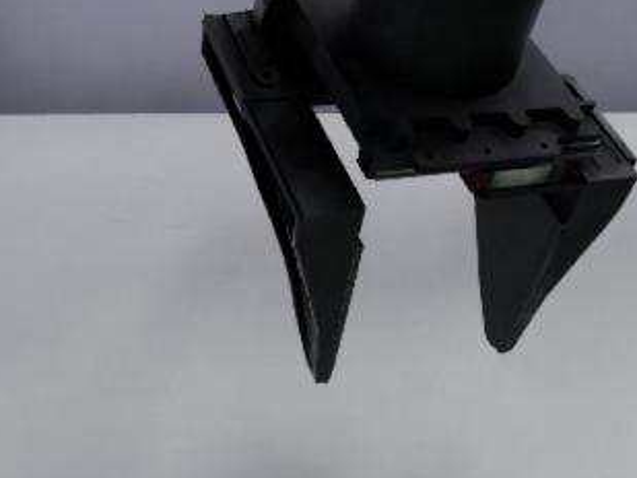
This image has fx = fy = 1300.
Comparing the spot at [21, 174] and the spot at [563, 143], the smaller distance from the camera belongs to the spot at [563, 143].
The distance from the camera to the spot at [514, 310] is 45.1 cm.
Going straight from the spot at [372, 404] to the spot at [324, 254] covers 21.0 cm.
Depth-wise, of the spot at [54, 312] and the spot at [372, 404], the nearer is the spot at [372, 404].
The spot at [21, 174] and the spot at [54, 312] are 27.6 cm apart.
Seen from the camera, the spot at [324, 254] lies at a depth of 38.9 cm.
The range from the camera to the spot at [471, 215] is 83.2 cm.
